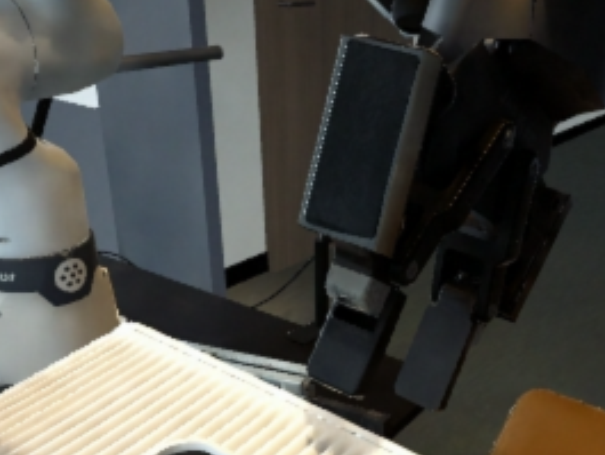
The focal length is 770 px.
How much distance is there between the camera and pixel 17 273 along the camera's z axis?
807mm

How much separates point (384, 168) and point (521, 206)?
8.0 centimetres

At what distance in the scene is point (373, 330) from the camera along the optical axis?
0.813ft

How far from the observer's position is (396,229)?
0.223 m

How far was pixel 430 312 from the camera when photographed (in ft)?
0.968

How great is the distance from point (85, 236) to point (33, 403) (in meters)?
0.564

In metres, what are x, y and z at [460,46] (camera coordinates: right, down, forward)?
(0.051, -0.057, 0.246)

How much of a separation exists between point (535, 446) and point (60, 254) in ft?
1.800

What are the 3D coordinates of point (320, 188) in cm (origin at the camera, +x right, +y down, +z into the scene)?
(0.6, -1.1, 23.1)

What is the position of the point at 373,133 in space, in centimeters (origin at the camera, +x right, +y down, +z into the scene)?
(2.1, -2.6, 22.0)

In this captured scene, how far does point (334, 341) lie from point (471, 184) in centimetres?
6.7

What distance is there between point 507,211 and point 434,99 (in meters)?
0.071

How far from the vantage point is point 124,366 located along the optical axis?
317 mm

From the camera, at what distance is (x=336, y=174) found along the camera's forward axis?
8.96 inches

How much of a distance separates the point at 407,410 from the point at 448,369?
632mm

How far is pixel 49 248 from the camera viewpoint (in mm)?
813

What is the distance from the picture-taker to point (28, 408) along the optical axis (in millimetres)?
297

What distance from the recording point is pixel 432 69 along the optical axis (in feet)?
0.706
